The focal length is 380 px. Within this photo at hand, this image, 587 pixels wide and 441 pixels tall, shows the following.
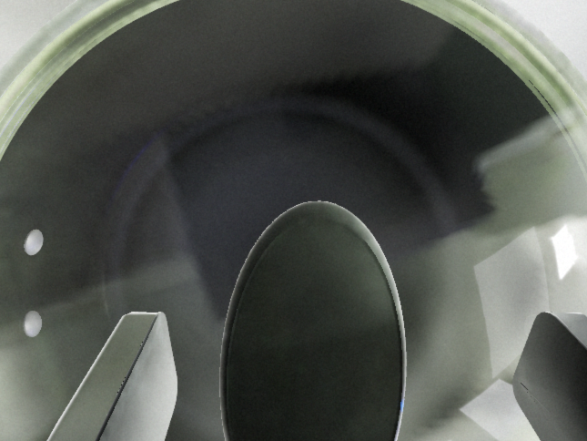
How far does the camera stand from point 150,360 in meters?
0.059

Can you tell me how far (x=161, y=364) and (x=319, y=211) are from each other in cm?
3.8

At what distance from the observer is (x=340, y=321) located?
0.220 ft

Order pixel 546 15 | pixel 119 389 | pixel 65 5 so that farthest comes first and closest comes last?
pixel 546 15, pixel 65 5, pixel 119 389

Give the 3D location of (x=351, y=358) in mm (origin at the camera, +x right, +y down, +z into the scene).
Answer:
(10, 25, 67)

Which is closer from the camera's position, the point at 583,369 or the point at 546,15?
the point at 583,369

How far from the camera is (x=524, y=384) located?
71mm

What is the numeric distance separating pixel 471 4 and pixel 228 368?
0.415 feet

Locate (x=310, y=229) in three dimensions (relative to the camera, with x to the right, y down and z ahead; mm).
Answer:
(3, 2, 68)

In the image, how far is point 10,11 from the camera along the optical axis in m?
0.157

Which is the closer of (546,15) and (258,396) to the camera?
(258,396)

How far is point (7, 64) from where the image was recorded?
11.1cm

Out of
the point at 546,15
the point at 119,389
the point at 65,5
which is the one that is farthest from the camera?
the point at 546,15

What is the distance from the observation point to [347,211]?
0.071 meters

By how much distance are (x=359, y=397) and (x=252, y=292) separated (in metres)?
0.027

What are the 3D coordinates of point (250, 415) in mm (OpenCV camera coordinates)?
(-8, 35, 66)

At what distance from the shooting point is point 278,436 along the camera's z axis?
66 millimetres

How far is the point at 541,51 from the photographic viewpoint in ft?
0.396

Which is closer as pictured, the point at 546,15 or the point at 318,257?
the point at 318,257

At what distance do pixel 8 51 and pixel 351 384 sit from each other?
0.211m

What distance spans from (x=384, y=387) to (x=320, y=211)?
0.034 meters

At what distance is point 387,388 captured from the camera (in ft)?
0.224
